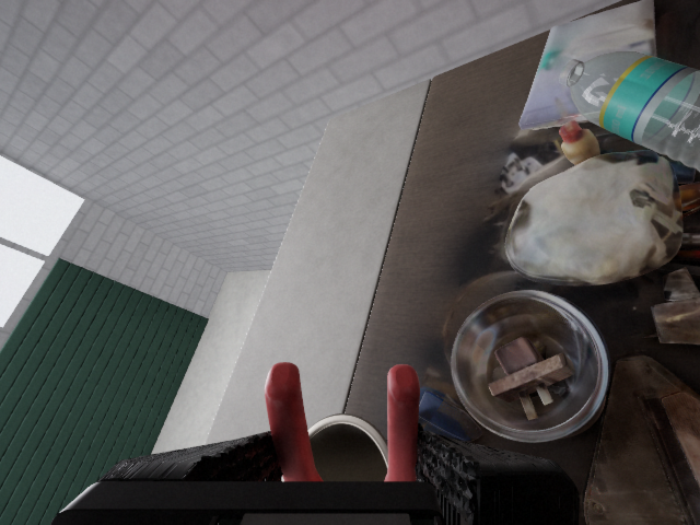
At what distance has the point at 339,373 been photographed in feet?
1.97

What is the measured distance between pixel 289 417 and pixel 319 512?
0.189 ft

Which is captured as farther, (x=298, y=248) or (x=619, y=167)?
(x=298, y=248)

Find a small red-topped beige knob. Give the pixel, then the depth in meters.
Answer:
(573, 143), 0.478 meters

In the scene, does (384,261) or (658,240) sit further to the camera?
(384,261)

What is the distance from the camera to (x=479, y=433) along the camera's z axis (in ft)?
1.38

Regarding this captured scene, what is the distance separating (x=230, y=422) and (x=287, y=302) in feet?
0.80

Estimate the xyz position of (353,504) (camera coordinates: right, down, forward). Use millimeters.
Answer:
(1, 44, 69)

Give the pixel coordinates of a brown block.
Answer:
[525,368]

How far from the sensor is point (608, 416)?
0.35m

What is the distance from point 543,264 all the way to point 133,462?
1.345 feet

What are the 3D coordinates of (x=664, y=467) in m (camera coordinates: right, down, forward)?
(0.267, 0.173, 0.309)

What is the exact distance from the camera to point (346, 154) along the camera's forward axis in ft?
2.91

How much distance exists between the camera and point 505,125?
2.032ft

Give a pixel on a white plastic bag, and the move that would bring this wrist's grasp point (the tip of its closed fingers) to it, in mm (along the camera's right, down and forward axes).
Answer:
(590, 208), offset (245, -129, 224)

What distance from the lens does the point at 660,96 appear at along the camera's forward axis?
0.37 metres

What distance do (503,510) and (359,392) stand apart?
50.2 centimetres

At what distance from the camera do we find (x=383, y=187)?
0.75m

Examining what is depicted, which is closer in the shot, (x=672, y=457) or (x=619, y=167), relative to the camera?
(x=672, y=457)

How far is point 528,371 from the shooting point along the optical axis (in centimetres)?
34.3
